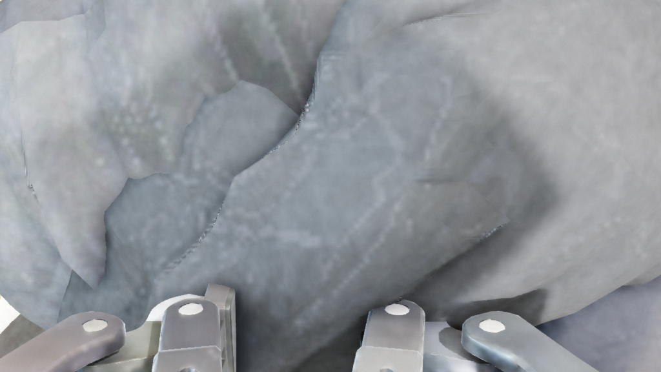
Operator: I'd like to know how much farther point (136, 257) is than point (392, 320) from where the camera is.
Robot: 0.046 m
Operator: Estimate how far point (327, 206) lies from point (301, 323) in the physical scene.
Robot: 0.027 m
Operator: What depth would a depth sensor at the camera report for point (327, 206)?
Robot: 0.146 m
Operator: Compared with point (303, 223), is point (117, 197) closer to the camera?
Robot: no
